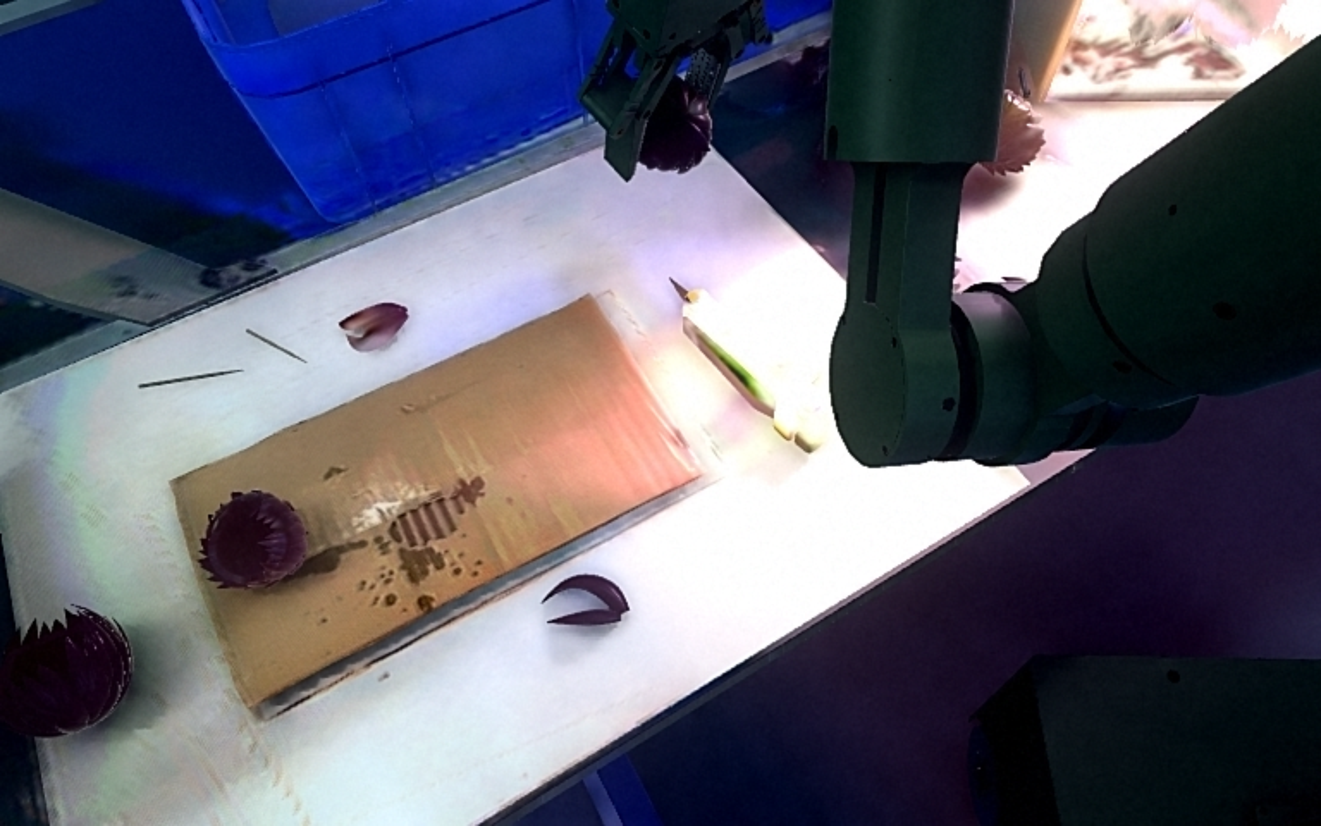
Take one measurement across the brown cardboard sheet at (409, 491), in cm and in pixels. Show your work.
True size ≈ 31.1 cm
Endpoints: (203, 598), (642, 371)
Size in the image = √((642 - 203)² + (598 - 371)²) = 494 px
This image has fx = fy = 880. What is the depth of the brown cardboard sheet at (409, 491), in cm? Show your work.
Distance = focal length · true size / size in the image = 880 · 31.1 / 494 = 55.4 cm
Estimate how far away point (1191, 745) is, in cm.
88.3
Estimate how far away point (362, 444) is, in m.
0.59
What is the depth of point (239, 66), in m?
0.58
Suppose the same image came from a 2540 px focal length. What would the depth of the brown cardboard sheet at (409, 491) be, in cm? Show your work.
Distance = focal length · true size / size in the image = 2540 · 31.1 / 494 = 159.9 cm
